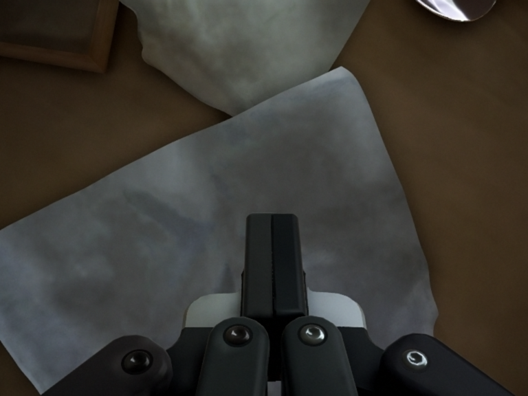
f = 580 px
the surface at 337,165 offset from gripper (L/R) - Right 25mm.
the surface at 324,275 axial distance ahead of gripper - 46mm.
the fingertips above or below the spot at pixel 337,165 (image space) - Below.
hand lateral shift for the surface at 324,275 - Right 21mm.
